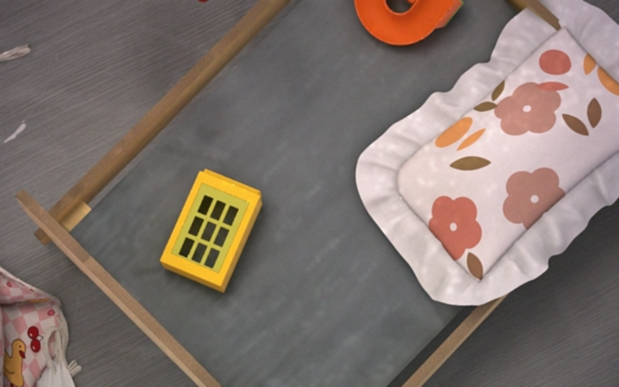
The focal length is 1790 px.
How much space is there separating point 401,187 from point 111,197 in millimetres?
282

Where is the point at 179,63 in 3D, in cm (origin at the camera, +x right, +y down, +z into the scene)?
(-13.5, -13.5, 185.9)

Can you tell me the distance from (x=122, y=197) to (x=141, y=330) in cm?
14.3

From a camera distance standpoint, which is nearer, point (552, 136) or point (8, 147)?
point (552, 136)

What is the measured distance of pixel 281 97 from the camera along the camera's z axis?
1.772m

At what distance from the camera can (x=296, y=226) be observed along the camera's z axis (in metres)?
1.741

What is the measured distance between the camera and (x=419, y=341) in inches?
67.36

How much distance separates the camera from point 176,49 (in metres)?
1.862

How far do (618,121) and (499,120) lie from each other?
0.366 feet

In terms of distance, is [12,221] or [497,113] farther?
[12,221]

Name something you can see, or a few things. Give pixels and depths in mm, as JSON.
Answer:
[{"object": "floral pillow", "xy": [493, 215], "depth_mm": 1679}, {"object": "yellow toy block", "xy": [245, 199], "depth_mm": 1708}]

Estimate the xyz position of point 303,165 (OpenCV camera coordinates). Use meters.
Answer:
(-0.006, -0.028, 1.756)

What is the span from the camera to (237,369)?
67.16 inches

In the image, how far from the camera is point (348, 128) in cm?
176.4

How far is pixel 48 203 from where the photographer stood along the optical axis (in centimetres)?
183.1

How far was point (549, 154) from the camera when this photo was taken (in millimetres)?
1676

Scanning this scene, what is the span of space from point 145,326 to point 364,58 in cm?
38.8
